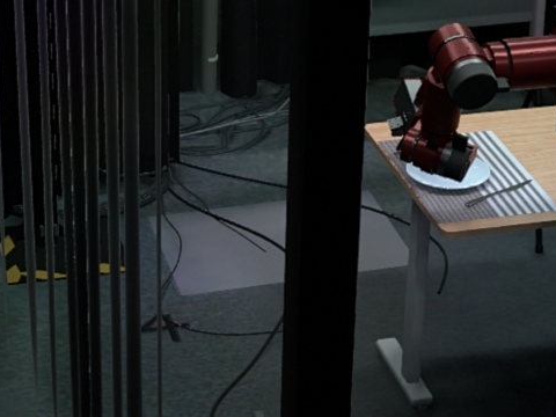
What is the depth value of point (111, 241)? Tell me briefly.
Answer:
2.8m or so.
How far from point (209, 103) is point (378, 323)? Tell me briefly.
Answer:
Around 1.6m, point to point.
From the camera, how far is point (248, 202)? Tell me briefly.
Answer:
Somewhere near 5.5m.
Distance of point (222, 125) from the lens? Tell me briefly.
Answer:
6.0m from the camera.
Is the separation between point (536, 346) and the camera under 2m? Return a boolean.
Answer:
false
